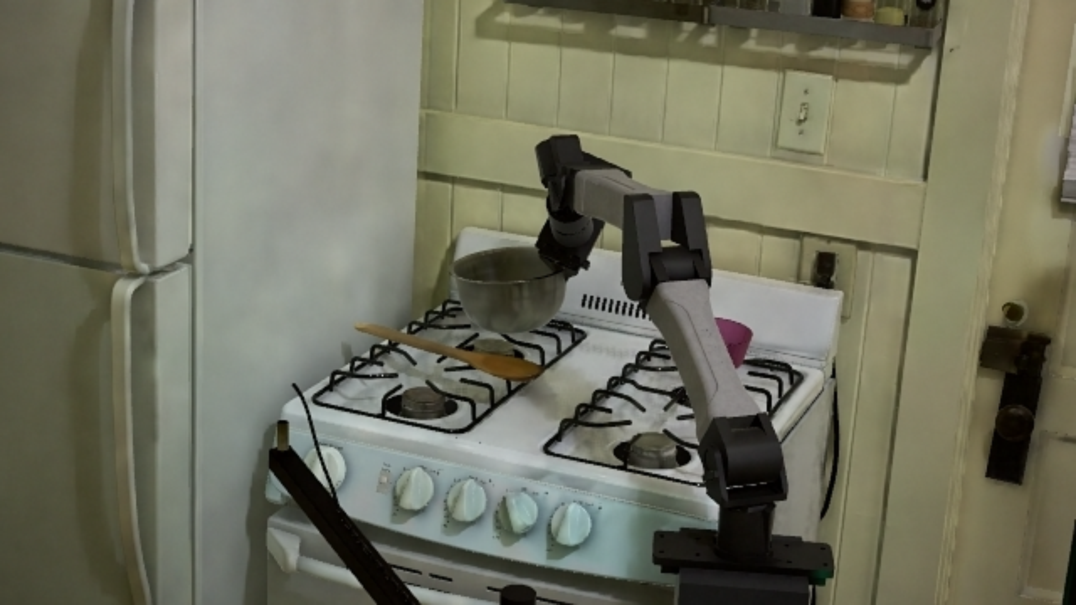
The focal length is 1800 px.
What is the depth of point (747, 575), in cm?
196.3
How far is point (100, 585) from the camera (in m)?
2.264
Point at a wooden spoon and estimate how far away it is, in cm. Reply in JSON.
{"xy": [506, 363], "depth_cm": 245.8}
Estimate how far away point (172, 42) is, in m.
2.044
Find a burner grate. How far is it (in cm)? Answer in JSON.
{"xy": [379, 363], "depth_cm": 245.0}
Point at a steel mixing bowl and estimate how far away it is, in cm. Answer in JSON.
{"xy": [488, 284], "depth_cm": 249.9}
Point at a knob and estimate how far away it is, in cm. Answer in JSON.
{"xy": [417, 494], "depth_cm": 225.9}
